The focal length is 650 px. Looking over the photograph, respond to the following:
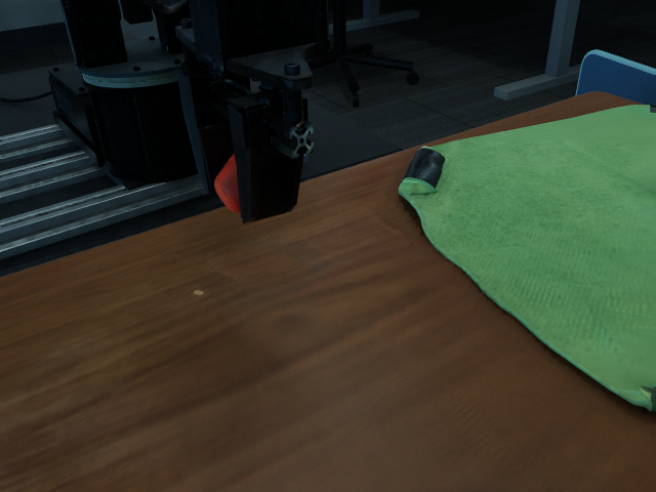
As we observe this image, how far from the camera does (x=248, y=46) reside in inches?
9.06

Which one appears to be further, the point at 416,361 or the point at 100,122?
the point at 100,122

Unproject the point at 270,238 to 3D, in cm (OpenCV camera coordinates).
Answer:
(-3.2, -0.4, 35.6)

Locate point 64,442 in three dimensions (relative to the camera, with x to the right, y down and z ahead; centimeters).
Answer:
(-9.7, 7.2, 23.7)

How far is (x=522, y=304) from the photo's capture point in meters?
0.296

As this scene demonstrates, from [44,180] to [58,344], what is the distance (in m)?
0.284

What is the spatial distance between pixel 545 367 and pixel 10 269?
1.133 ft

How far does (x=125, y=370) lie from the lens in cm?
26.9

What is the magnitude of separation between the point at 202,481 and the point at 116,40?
13.20 inches

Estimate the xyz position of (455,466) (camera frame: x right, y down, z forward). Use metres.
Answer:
(0.044, 0.077, 0.224)

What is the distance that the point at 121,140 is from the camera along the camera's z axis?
47.1 centimetres

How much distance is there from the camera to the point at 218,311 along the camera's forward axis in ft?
0.990

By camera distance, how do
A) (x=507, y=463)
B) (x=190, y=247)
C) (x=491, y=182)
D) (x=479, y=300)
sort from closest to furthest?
(x=507, y=463), (x=479, y=300), (x=190, y=247), (x=491, y=182)

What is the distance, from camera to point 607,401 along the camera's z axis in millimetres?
248

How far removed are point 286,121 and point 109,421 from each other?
13.2 cm

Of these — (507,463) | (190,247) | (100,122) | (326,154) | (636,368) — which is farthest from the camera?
(326,154)

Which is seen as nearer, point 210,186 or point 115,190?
point 210,186

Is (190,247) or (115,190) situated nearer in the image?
(190,247)

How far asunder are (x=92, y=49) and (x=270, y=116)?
0.278 metres

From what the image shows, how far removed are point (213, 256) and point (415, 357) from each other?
0.127 meters

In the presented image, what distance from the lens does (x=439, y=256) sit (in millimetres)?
337

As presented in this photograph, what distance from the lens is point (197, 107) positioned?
261mm

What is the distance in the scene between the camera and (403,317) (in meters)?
0.295
